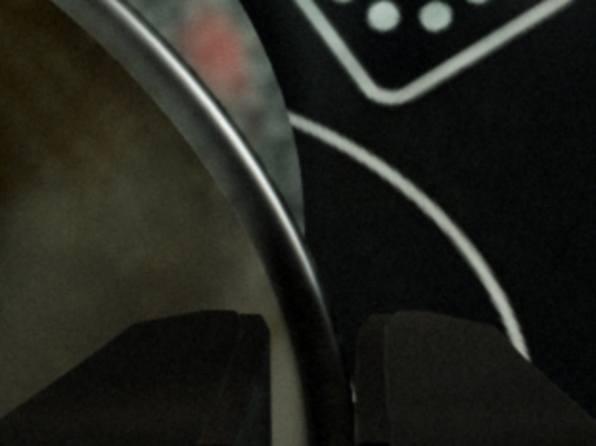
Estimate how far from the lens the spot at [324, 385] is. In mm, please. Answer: 108 millimeters
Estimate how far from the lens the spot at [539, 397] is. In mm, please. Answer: 94 millimeters
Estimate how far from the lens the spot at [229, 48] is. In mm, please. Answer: 123 millimeters
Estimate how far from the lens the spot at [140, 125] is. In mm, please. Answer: 155 millimeters
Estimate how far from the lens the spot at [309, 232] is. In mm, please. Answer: 163 millimeters
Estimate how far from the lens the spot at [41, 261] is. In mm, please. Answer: 165 millimeters
